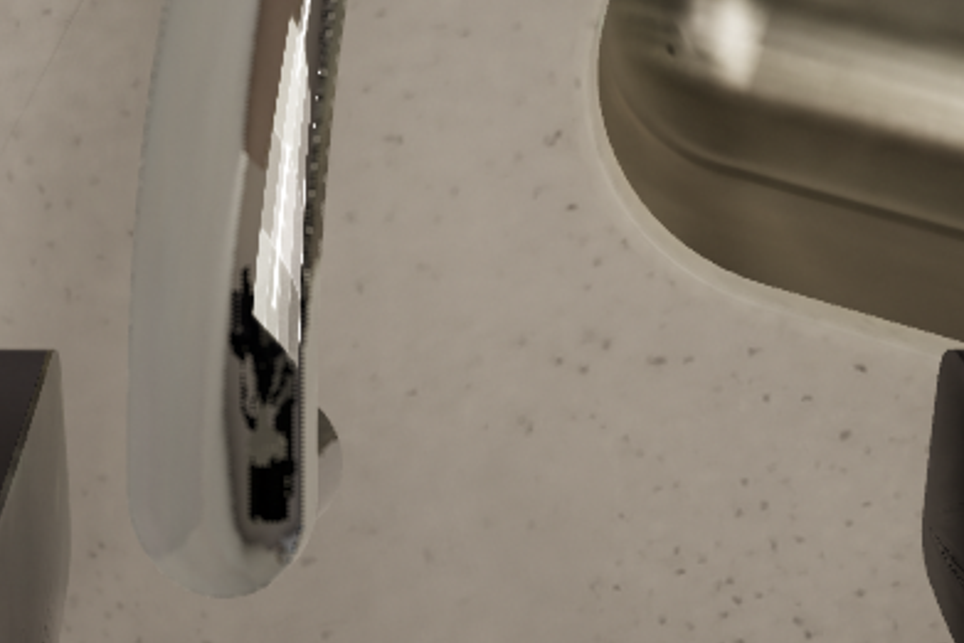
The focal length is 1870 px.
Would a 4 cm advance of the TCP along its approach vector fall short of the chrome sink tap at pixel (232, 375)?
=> yes
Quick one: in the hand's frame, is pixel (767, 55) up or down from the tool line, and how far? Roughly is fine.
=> You'd move 7 cm down.
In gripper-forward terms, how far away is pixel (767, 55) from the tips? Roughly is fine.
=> About 33 cm along the axis.
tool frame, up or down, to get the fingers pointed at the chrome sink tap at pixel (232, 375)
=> Go down.
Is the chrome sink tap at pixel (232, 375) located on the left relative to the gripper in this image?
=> yes
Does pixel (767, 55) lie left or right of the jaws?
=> Hmm, right.
